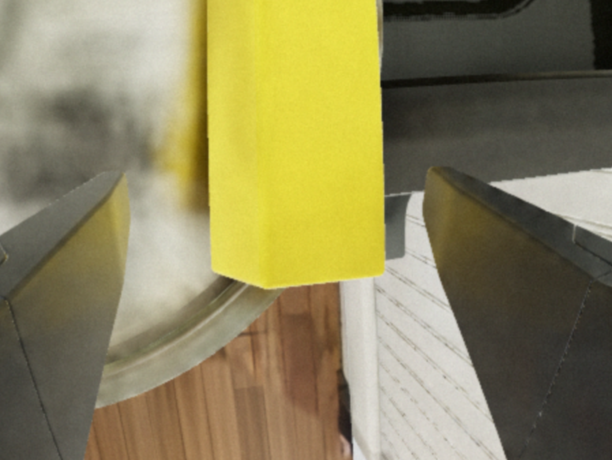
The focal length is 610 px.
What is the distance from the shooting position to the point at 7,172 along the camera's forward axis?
0.401 feet

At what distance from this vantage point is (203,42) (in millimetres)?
130

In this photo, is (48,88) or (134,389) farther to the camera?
(134,389)

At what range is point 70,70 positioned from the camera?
0.120 meters

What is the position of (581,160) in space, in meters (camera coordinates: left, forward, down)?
(-0.084, 0.172, -0.021)

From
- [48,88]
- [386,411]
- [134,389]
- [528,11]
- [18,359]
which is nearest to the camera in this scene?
[18,359]

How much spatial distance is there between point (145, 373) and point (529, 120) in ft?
0.401

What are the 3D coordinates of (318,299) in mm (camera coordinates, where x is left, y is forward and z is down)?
(-24, 1147, 132)

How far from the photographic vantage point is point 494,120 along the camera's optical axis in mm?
158

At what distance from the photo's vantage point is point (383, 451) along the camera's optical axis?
100.4 cm

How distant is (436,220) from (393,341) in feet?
2.686

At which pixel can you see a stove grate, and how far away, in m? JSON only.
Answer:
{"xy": [438, 133], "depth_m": 0.155}

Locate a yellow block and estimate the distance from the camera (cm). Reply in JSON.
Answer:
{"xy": [270, 174], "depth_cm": 10.6}

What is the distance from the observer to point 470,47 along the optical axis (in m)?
0.185

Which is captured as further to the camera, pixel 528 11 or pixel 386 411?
pixel 386 411

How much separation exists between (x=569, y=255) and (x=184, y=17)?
95mm

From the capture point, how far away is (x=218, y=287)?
0.148 meters

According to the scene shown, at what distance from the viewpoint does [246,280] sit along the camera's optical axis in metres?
0.113

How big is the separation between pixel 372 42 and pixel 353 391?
3.619 ft
